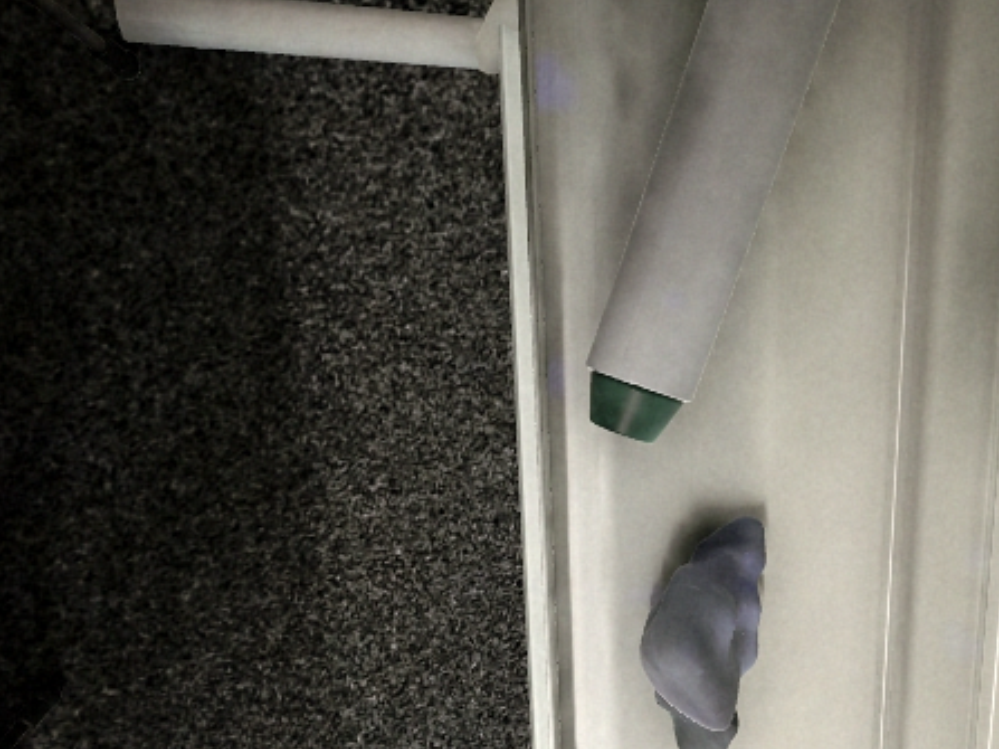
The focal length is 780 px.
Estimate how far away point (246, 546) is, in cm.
75.5
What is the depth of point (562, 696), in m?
0.140
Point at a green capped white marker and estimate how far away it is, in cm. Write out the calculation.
Position in the image: (671, 320)
Edges: (664, 133), (775, 173)
Size in pixels = √((775 - 664)² + (173 - 133)²) = 118 px
Real size ≈ 1.7 cm
Depth = focal length · real size / size in pixels = 780 · 1.7 / 118 = 11.2 cm
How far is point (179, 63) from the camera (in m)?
0.664
